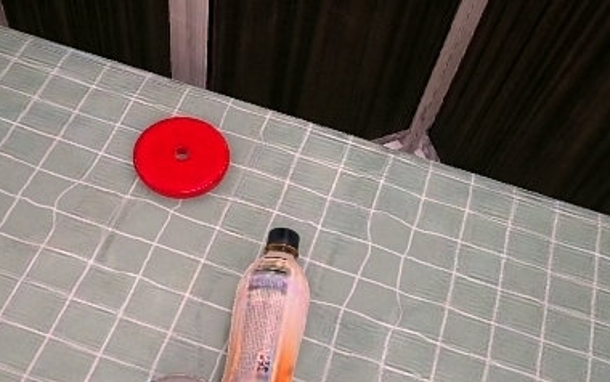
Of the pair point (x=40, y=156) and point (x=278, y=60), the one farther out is point (x=278, y=60).
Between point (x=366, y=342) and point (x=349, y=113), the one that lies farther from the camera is point (x=349, y=113).
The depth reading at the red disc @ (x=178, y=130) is 27 inches.
